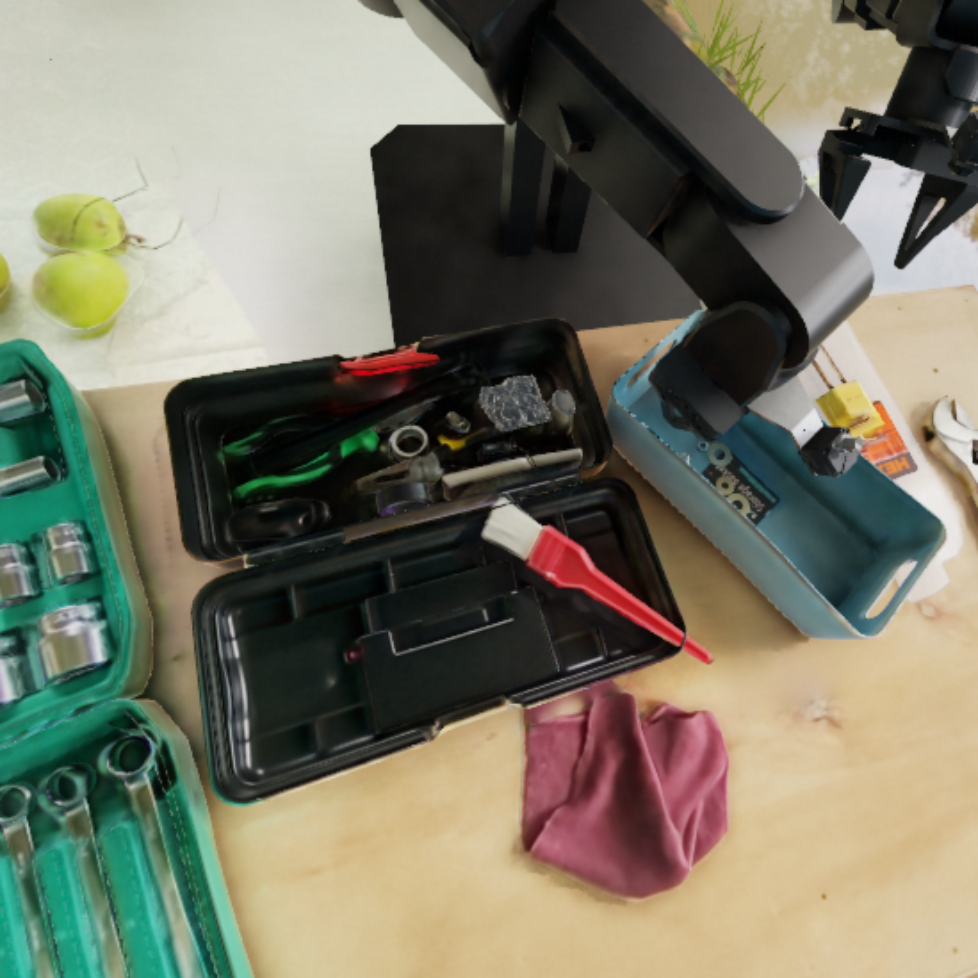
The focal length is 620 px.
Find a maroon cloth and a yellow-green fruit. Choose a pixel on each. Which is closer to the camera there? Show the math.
Maroon cloth: pixel (640, 822), depth ≈ 44.4 cm
Yellow-green fruit: pixel (107, 284), depth ≈ 118.2 cm
Comparison: 44.4 < 118.2
Closer to the camera: maroon cloth
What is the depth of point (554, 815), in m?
0.447
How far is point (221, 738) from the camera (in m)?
0.377
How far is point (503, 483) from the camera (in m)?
0.501
